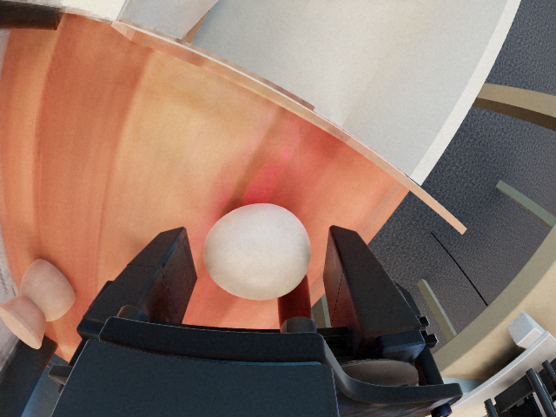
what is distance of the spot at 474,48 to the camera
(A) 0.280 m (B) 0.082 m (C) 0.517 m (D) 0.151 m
(B)
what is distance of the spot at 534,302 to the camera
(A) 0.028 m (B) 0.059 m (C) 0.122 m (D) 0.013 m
(C)
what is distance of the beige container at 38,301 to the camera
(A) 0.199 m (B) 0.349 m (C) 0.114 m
(C)
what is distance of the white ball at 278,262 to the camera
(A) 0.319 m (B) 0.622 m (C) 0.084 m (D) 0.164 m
(C)
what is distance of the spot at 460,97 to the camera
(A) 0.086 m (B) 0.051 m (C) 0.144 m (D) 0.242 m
(A)
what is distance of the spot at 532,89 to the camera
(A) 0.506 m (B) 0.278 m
(A)
